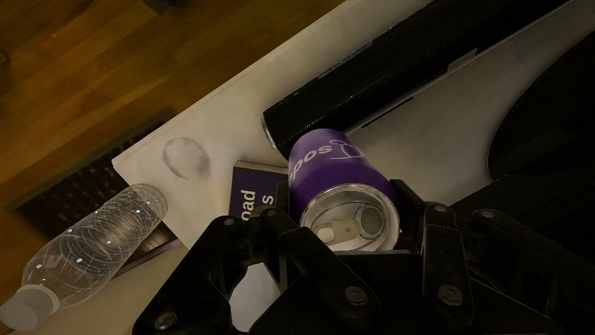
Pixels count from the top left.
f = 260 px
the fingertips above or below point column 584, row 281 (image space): above
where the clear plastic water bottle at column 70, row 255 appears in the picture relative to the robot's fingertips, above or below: below
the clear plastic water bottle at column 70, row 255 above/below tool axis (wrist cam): down 74 millimeters
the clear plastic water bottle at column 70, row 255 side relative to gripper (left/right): left
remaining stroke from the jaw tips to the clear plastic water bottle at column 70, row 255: 35 millimeters
